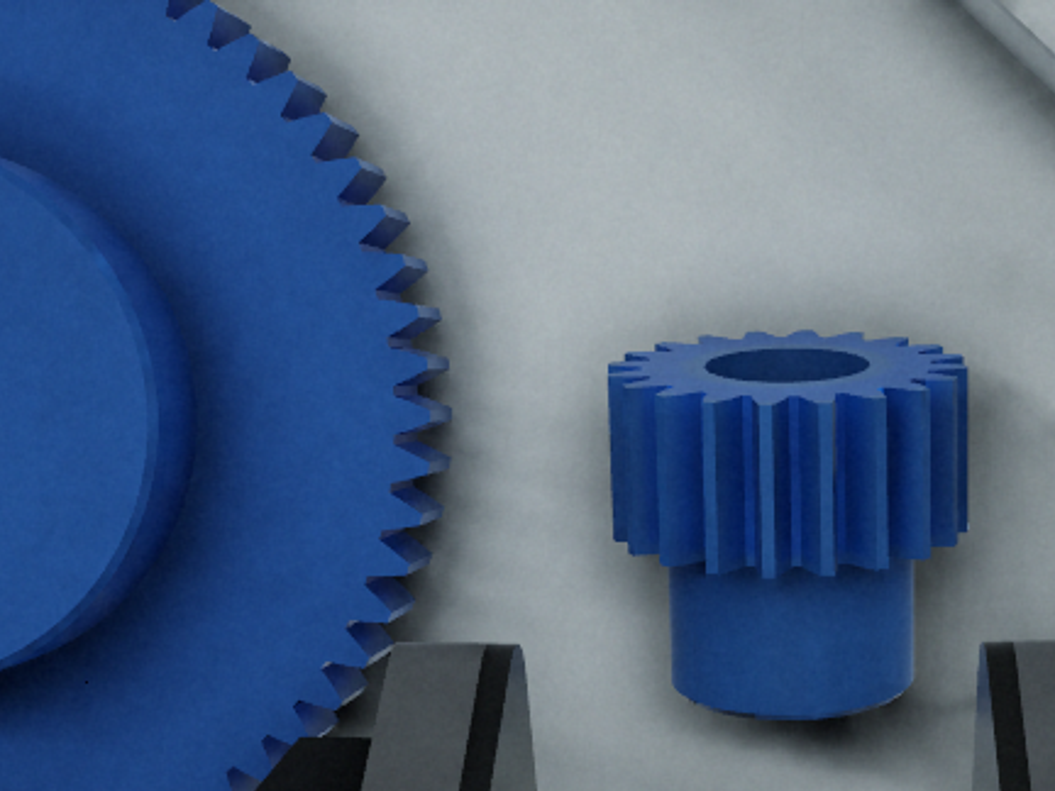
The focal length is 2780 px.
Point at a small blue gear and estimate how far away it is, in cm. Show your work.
Location: (853, 447)
Edge pixels: (786, 334), (792, 719)
Apparent span = sqrt((792 - 786)^2 + (719 - 334)^2) = 385 px
Real span: about 2.5 cm
Depth = focal length * real span / apparent span = 2780 * 2.5 / 385 = 18.1 cm
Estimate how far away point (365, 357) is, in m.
0.175
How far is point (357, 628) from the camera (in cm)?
18.0
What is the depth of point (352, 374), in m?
0.175
